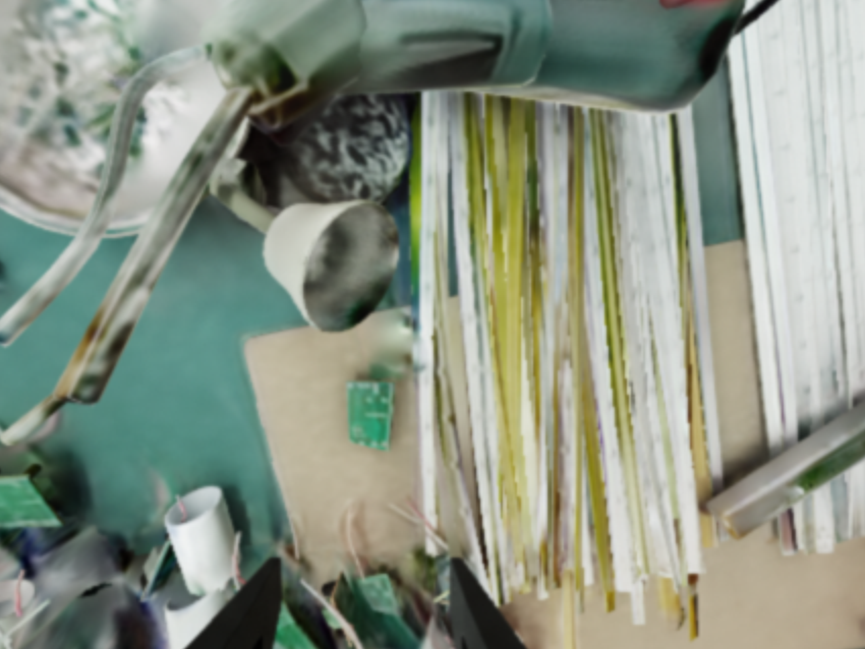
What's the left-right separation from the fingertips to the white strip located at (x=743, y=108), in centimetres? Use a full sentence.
Measured sideways from the fingers, the position of the white strip located at (x=743, y=108) is 17.4 centimetres right.
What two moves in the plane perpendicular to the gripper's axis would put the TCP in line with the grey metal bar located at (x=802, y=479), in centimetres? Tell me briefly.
Shift 21.1 centimetres right and 2.5 centimetres down.
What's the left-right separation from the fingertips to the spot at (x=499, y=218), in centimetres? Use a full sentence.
Measured sideways from the fingers, the position of the spot at (x=499, y=218) is 6.2 centimetres right.
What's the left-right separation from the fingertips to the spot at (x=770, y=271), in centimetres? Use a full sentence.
Measured sideways from the fingers, the position of the spot at (x=770, y=271) is 19.6 centimetres right.
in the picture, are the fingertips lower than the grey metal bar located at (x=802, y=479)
Yes.
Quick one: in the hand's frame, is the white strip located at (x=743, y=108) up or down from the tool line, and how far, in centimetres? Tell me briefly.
It's 15.2 centimetres up.
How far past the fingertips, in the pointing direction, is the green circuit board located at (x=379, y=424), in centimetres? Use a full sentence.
In the pointing direction, the distance still to close between the jaws and the green circuit board located at (x=379, y=424) is 7.9 centimetres.
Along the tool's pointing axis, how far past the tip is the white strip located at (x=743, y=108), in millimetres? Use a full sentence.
For the fingertips to be even with the white strip located at (x=743, y=108), the arm must advance 90 millimetres.
